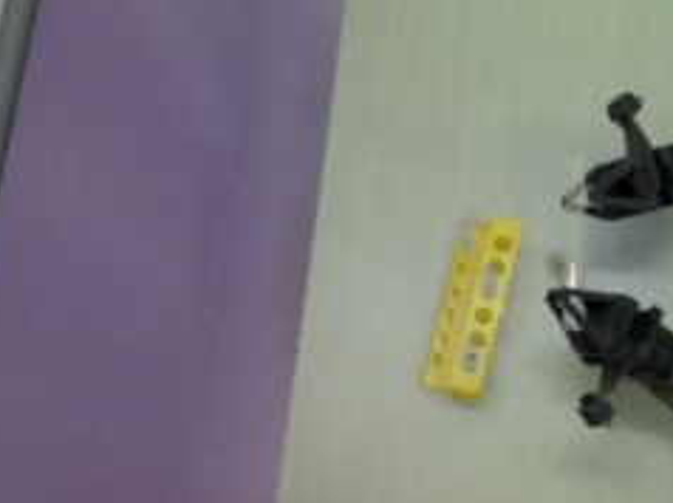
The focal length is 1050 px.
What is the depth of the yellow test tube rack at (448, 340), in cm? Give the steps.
Physical size ≈ 24.5 cm
Edges: (450, 395), (494, 217)
Apparent size = √((494 - 450)² + (395 - 217)²) = 183 px
Depth = focal length × physical size / apparent size = 1050 × 24.5 / 183 = 140.6 cm
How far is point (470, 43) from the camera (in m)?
1.535
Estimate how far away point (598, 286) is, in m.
1.411
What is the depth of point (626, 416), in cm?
136.3
